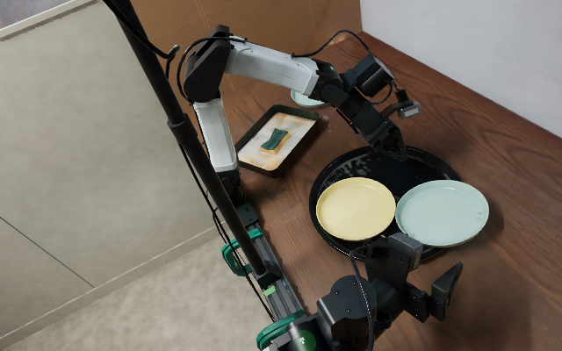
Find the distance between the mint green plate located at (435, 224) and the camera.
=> Approx. 0.776m.
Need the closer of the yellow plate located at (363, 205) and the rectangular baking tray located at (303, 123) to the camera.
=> The yellow plate.
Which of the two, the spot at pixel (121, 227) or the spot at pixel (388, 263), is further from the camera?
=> The spot at pixel (121, 227).
